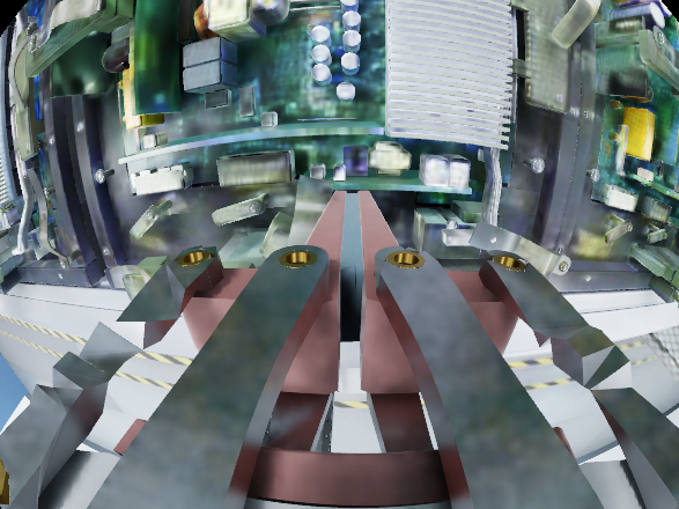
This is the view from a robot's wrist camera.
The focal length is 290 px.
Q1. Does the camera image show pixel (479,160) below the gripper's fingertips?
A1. No

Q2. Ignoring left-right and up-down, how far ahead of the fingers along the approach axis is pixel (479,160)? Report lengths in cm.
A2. Approx. 3.9 cm

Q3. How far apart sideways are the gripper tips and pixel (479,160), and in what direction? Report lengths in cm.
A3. Right by 6.6 cm

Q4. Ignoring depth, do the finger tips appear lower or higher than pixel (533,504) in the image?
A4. Higher

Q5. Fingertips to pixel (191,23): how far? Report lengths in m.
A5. Approx. 0.132 m

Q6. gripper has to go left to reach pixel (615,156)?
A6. No

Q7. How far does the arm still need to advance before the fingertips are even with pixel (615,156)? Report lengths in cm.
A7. Approx. 4.1 cm

